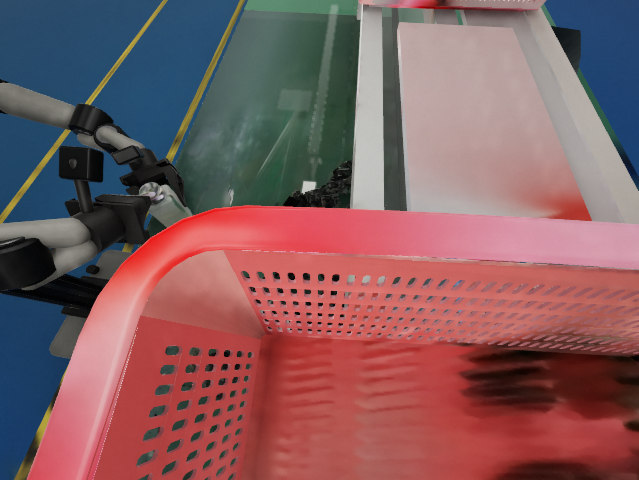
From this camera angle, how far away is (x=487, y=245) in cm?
10.9

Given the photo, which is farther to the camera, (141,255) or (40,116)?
(40,116)

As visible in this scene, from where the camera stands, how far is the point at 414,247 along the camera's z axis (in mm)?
108

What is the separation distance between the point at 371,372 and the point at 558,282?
0.133 meters

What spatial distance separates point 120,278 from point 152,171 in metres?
0.535

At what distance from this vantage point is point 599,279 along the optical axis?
112mm

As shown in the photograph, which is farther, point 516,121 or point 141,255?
point 516,121

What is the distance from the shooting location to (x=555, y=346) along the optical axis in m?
0.190

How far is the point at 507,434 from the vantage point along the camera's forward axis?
176 mm

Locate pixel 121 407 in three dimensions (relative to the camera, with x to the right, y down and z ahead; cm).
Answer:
(-7.1, 6.0, 9.0)

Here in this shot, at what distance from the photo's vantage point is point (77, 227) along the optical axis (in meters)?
0.315

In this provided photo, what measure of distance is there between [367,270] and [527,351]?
180mm

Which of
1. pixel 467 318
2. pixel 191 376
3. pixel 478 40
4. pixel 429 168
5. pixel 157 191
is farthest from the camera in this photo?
pixel 157 191

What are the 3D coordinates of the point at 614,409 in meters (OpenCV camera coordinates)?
(0.215, 0.123, 0.182)

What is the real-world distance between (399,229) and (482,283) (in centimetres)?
5.3

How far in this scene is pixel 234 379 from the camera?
43.8cm

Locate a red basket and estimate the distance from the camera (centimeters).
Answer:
(520, 425), 17.8 centimeters

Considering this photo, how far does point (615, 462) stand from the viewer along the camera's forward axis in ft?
0.557
